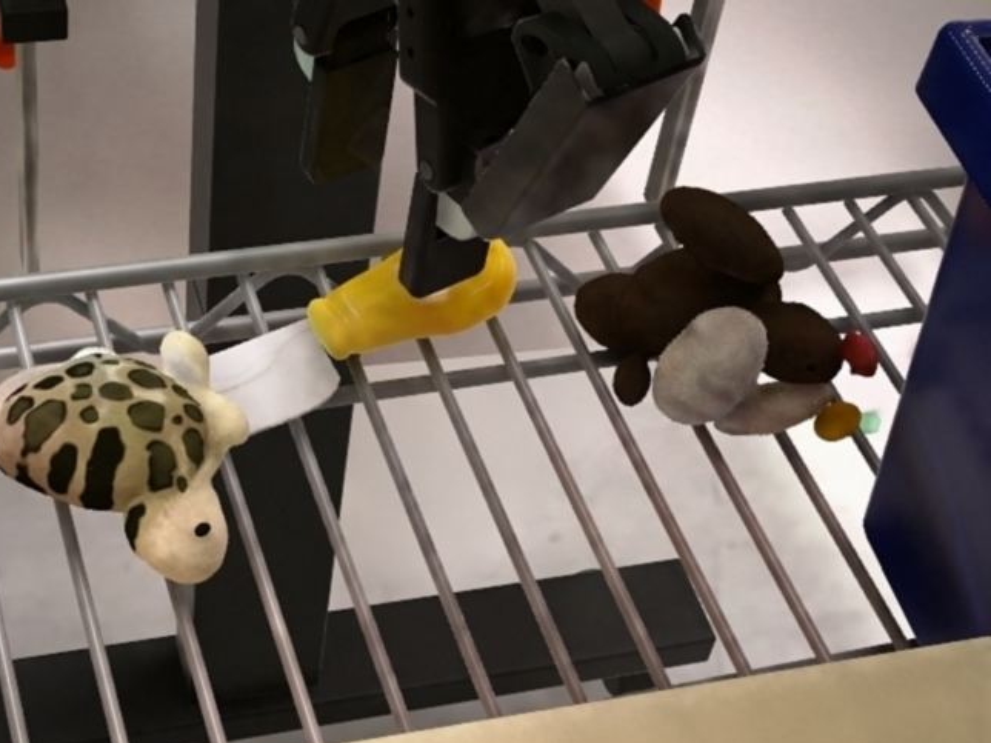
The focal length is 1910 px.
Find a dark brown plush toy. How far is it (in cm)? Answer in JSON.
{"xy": [736, 273], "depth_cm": 46.5}
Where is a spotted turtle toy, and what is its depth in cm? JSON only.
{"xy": [182, 437], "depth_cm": 42.1}
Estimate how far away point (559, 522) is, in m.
1.428
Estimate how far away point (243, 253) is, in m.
0.497
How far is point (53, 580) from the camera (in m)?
1.338
